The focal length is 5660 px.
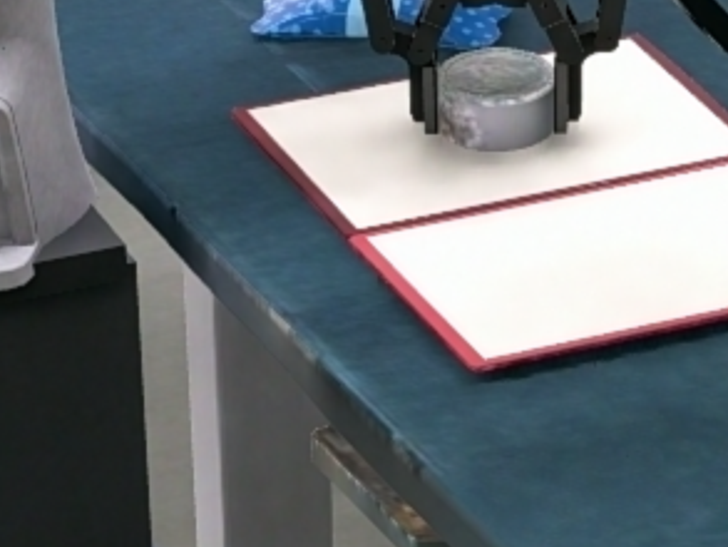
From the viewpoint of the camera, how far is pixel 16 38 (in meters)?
2.622

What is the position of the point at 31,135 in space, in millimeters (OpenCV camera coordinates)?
(-155, -64, 2631)

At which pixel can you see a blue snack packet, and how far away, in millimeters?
[304, 1], 2901 millimeters

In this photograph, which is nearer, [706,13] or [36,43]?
[706,13]

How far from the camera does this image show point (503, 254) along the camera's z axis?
8.690ft

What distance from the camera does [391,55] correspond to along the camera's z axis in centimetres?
287.0

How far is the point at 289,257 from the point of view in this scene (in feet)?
8.748

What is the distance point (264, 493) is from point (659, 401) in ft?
3.879

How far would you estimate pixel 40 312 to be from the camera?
266.3cm

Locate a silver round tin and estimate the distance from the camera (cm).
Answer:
[465, 125], 275.3 cm

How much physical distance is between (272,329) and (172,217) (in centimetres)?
12.4

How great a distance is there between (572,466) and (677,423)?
6.0 cm

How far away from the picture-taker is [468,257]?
264.8 cm

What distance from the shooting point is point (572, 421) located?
98.79 inches

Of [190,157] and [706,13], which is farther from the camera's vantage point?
[190,157]

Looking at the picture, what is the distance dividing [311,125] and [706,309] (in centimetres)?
28.9

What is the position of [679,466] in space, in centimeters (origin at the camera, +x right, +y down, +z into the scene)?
(13.8, 8.4, 246.9)

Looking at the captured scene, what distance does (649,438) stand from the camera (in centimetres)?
249.2

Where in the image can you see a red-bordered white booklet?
(518,269)
